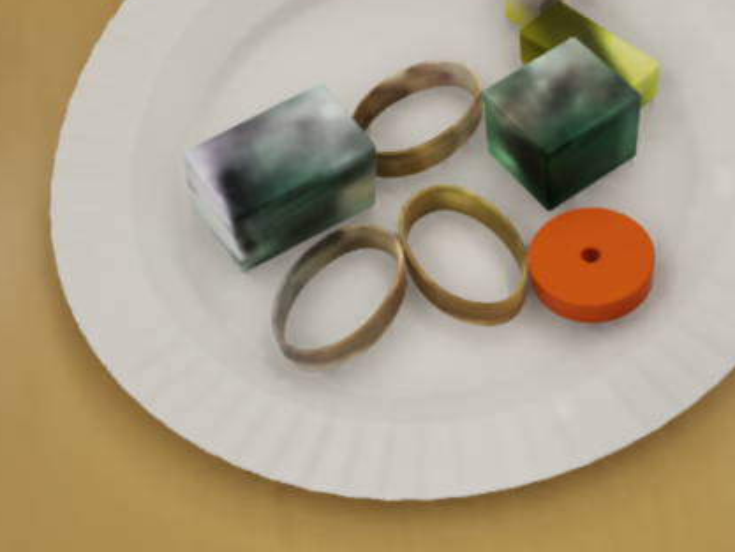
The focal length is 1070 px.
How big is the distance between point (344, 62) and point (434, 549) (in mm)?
163

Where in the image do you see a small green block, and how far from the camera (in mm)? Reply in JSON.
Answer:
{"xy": [577, 96], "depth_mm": 295}

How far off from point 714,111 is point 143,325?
0.177m

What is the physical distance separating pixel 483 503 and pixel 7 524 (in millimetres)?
122

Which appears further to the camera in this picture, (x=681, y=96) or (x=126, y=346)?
(x=681, y=96)

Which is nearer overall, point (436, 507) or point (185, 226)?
point (436, 507)

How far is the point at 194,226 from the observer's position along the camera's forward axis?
32.5 centimetres

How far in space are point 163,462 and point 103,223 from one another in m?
0.073

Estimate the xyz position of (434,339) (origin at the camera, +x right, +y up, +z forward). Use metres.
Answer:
(0.019, -0.018, 0.296)

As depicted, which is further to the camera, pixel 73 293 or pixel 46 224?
pixel 46 224

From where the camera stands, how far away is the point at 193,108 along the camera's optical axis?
344 mm

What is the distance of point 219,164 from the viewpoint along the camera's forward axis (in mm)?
298

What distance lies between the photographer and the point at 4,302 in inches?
12.62

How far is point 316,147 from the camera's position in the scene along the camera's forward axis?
0.972 ft

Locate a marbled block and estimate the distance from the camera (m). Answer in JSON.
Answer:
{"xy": [270, 187], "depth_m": 0.292}

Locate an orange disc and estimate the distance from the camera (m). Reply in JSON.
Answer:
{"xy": [594, 253], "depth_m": 0.291}

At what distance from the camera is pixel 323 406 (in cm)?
28.2

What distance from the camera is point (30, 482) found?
0.291 m

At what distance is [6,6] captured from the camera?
38.4cm

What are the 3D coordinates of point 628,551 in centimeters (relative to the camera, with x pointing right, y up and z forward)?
(6.5, -6.8, 26.1)

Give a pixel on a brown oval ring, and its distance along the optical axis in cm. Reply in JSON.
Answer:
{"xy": [316, 253], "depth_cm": 30.3}
